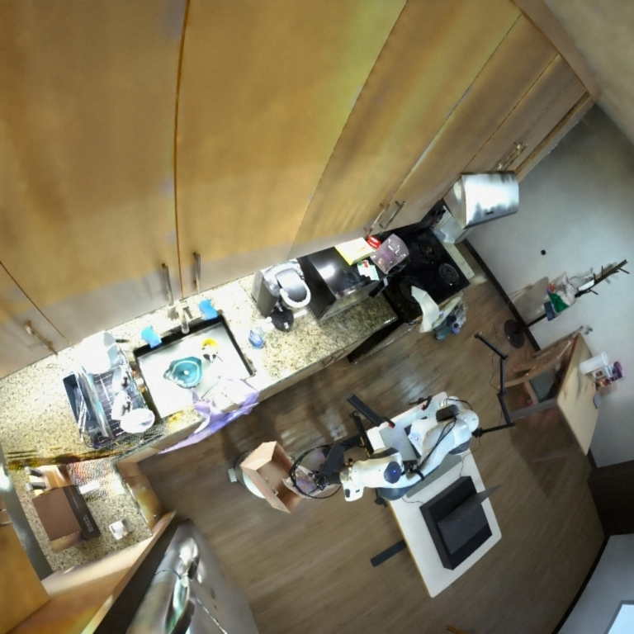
Input: Find the depth of the purple cloth @ 203,407. (in cm) Just the number.
Output: 137.0
Input: What's the spatial distance between the cabinet door @ 436,60 and the laptop @ 463,528? (in cm) Just the number.
Output: 213.9
Input: Tell me which of the laptop @ 463,528 and pixel 304,44 is more distant from the lens.
Output: laptop @ 463,528
Input: Can you see whether pixel 81,184 or the cabinet door @ 436,60 is farther from the camera?
Output: cabinet door @ 436,60
Input: What's the depth to pixel 164,607? (in cm) Just the number.
Output: 51.6
Input: Pixel 135,309 and pixel 179,380: which one is nearer to the camera?
Output: pixel 135,309
